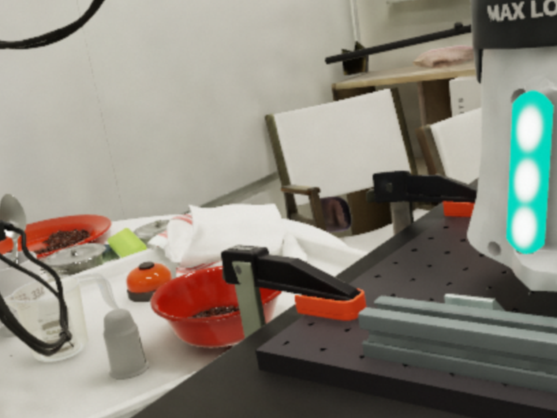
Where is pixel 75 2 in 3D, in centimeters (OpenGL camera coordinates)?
(-49.2, 50.1, -178.4)

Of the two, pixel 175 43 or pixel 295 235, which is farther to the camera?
pixel 175 43

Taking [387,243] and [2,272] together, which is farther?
[2,272]

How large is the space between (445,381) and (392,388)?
0.027 m

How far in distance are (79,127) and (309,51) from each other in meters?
1.036

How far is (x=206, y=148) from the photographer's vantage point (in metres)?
2.178

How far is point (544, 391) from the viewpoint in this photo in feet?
1.081

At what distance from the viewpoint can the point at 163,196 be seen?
204.1 centimetres

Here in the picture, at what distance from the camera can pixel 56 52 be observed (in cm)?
174.4

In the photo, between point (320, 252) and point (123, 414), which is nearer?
point (123, 414)

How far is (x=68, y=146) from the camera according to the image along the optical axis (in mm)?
1781

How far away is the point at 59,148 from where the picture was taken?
175.9 centimetres

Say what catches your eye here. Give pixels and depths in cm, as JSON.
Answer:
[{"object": "chair", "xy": [307, 145], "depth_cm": 238.3}, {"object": "white red striped towel", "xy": [264, 226], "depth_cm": 113.4}, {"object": "grey shaker", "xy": [130, 354], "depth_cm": 79.2}]

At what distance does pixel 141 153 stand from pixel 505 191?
167.6 centimetres

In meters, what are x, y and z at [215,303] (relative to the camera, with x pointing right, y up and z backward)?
(-0.081, -0.121, -0.932)

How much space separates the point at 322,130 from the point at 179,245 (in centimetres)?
136.9

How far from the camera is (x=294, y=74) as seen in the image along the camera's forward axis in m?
2.514

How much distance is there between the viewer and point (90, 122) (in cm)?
183.2
